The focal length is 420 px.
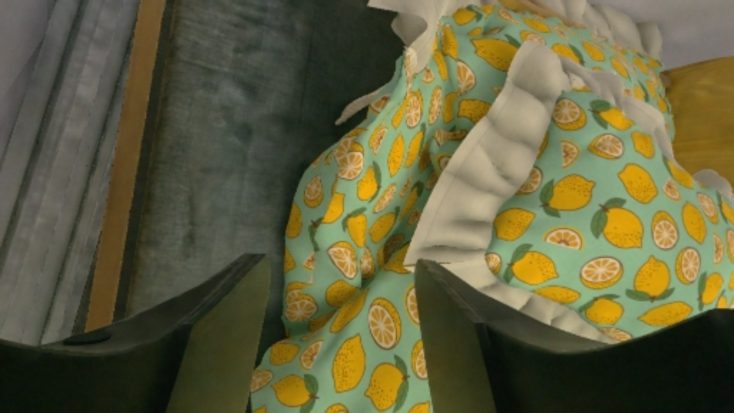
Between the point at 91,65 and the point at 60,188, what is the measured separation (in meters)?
0.091

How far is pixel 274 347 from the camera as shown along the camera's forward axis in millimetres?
240

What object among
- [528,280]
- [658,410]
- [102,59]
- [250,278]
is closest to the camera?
[658,410]

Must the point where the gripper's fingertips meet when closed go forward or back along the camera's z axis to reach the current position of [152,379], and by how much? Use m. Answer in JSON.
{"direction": "back", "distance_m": 0.072}

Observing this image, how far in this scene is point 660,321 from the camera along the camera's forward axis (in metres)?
0.245

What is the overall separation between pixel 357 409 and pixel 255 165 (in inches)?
5.82

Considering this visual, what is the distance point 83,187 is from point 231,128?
0.126m

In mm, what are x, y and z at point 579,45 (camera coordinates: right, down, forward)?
(160, -122, 315)

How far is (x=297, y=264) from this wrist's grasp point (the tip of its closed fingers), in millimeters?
117

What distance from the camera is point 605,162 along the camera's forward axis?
228mm

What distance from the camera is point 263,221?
9.93 inches

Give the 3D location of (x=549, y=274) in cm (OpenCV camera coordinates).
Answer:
(10.2, 3.8, 23.3)

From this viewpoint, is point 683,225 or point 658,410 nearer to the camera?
point 658,410

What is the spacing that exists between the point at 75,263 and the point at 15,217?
0.053 m

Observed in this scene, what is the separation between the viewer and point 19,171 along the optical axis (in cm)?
28.2

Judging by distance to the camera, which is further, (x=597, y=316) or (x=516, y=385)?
(x=597, y=316)

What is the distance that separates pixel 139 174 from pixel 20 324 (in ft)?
0.425

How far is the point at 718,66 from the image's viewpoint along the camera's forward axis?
0.406 m

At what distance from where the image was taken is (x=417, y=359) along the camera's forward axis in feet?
0.782

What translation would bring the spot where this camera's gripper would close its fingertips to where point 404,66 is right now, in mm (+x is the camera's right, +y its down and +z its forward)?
(25, -78, 48)

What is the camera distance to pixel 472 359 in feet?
0.283

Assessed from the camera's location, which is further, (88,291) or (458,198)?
(88,291)

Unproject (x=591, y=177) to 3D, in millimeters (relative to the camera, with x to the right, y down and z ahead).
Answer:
(123, -16, 228)

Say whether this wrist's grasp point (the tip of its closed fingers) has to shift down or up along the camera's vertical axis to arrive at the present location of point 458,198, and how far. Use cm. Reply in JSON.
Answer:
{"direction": "up", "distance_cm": 2.0}

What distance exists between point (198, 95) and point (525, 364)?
21.6 centimetres

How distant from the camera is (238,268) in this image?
0.121 metres

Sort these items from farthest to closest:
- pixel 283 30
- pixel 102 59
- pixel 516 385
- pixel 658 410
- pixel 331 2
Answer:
pixel 102 59 > pixel 331 2 > pixel 283 30 > pixel 516 385 > pixel 658 410
